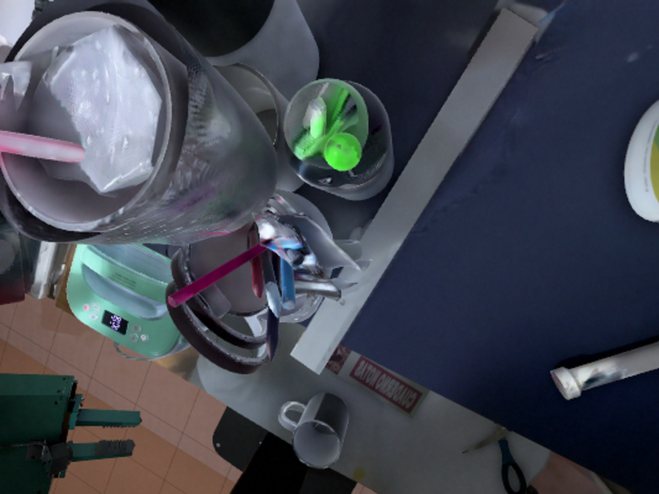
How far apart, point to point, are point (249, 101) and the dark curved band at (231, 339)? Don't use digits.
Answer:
nineteen centimetres
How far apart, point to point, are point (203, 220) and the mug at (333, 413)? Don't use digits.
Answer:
fifty-six centimetres
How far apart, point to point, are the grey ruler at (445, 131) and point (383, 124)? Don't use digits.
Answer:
thirteen centimetres
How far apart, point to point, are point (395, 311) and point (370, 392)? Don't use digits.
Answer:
forty-two centimetres
